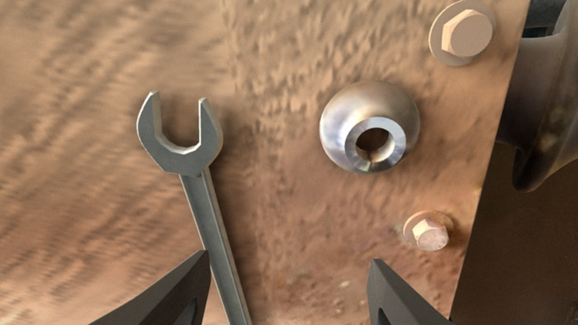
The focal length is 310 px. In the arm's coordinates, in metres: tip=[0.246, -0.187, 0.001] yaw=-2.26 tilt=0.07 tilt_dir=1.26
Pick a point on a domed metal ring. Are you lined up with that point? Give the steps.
Domed metal ring: at (363, 107)
Spot straight below the gripper: (300, 180)
Offset right in the picture ≈ 0.023 m
Offset up in the picture ≈ 0.044 m
Picture right, in the arm's axes = (cos(yaw), sin(yaw)) = (cos(-2.26), sin(-2.26)) = (-0.636, -0.772)
Picture up, in the arm's axes = (-sin(yaw), cos(yaw)) = (0.772, -0.636)
Move = offset right × picture right + offset up × picture up = 0.023 × (-0.636, -0.772) + 0.044 × (0.772, -0.636) = (0.019, -0.046) m
New position = tip + move = (0.246, -0.187) + (0.019, -0.046) = (0.265, -0.233) m
Length of the move = √(0.019² + (-0.046)²) = 0.050 m
Lined up (within 0.02 m)? 0.050 ≥ 0.02, so no
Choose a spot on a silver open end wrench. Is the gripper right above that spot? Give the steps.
Silver open end wrench: at (208, 223)
Spot straight below the gripper: (300, 180)
Offset right in the picture ≈ -0.048 m
Offset up in the picture ≈ -0.027 m
Picture right, in the arm's axes = (cos(yaw), sin(yaw)) = (cos(-2.26), sin(-2.26)) = (-0.636, -0.772)
Picture up, in the arm's axes = (-sin(yaw), cos(yaw)) = (0.772, -0.636)
Move = offset right × picture right + offset up × picture up = -0.048 × (-0.636, -0.772) + (-0.027) × (0.772, -0.636) = (0.010, 0.054) m
New position = tip + move = (0.246, -0.187) + (0.010, 0.054) = (0.256, -0.133) m
Length of the move = √(0.010² + 0.054²) = 0.055 m
Lined up (within 0.02 m)? 0.055 ≥ 0.02, so no
